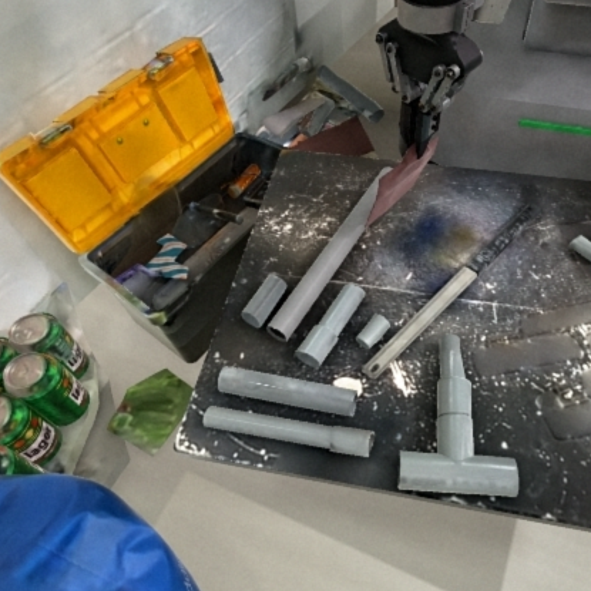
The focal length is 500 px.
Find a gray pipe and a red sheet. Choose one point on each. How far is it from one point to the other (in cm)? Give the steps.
Gray pipe: at (319, 348), depth: about 52.8 cm
Red sheet: at (410, 171), depth: about 53.9 cm
Difference in the image plane: about 21.2 cm
Depth difference = 53.9 - 52.8 = 1.1 cm
Distance = sqrt(difference in the image plane^2 + depth difference^2) = sqrt(21.2^2 + 1.1^2) = 21.2 cm
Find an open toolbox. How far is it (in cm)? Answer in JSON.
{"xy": [175, 111], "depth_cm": 80.2}
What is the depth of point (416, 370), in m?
0.537
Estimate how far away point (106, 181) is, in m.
0.763
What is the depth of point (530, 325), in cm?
56.3
